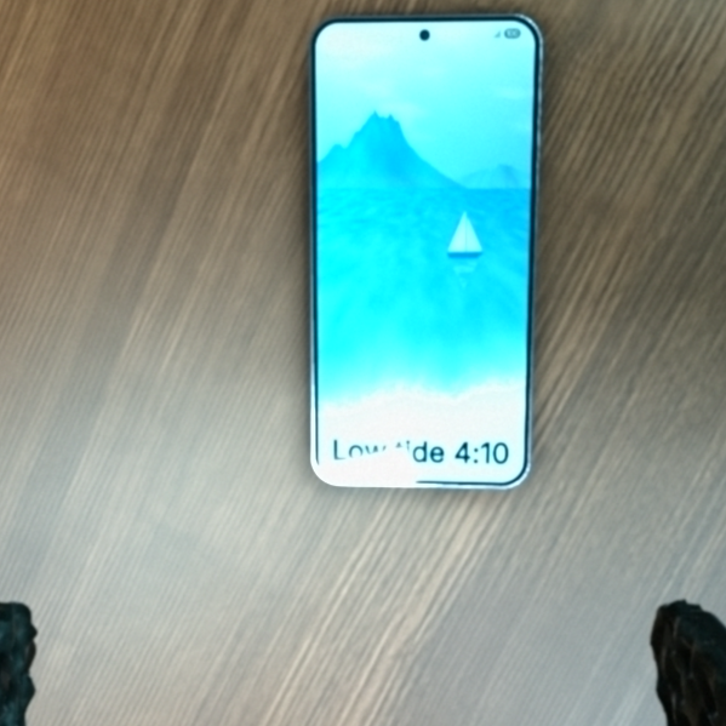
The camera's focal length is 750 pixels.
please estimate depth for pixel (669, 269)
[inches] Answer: I'd estimate 9.4 in.
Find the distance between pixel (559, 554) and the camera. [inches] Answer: Close to 10.1 in.
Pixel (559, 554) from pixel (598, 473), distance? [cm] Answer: Close to 3.1 cm.
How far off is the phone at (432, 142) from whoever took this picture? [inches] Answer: About 9.0 in from the camera.
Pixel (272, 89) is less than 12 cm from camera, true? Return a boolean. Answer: false
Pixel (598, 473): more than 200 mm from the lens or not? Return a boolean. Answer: true
